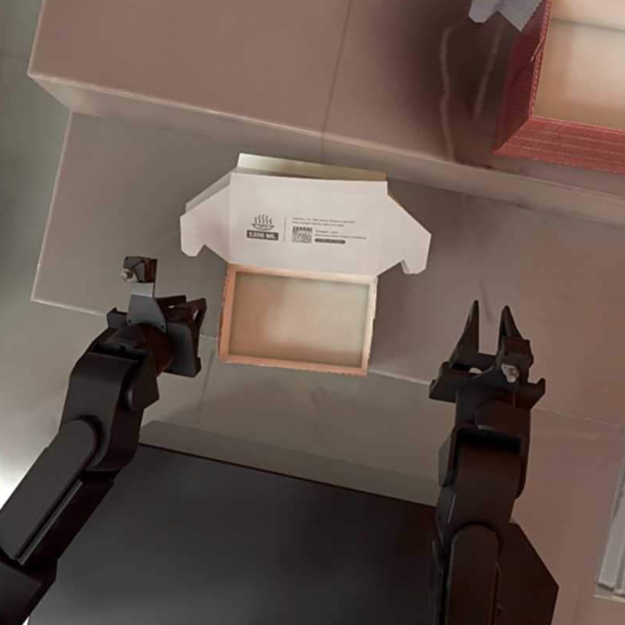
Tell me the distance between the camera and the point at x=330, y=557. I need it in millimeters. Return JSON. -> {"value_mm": 1073}
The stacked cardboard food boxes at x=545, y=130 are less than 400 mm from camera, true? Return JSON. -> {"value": false}
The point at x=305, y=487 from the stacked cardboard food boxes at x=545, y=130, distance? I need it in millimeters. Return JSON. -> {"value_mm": 497}
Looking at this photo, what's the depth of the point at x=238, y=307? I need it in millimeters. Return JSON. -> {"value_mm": 1149}
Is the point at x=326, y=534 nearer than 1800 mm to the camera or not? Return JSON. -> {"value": true}
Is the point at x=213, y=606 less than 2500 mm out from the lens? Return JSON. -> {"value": true}
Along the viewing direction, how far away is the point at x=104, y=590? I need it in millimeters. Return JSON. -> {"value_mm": 1077}
